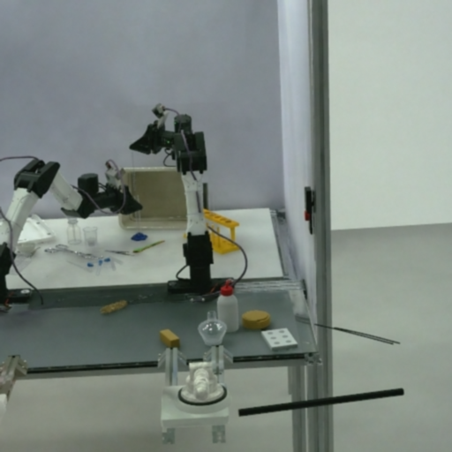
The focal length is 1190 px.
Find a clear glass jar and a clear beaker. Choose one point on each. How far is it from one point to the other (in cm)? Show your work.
Clear glass jar: at (76, 233), depth ≈ 402.7 cm
Clear beaker: at (92, 233), depth ≈ 397.9 cm
Gap in the image plane ≈ 5.9 cm
Depth gap = 402.7 - 397.9 = 4.8 cm
Distance = √(gap in the image plane² + depth gap²) = √(5.9² + 4.8²) = 7.6 cm
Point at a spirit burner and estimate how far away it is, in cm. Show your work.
Pixel: (210, 328)
Opposite edges: (202, 338), (222, 321)
Span in the image = √((222 - 202)² + (338 - 321)²) = 26 px
True span ≈ 6.8 cm
Depth = focal length × true span / span in the image = 1190 × 6.8 / 26 = 311.2 cm
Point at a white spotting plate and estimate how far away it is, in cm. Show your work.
Pixel: (277, 336)
Opposite edges: (265, 341), (292, 337)
Span in the image = √((292 - 265)² + (341 - 337)²) = 27 px
True span ≈ 7.5 cm
Depth = focal length × true span / span in the image = 1190 × 7.5 / 27 = 330.6 cm
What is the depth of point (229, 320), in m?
3.254
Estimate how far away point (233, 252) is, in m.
3.893
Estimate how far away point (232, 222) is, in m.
3.889
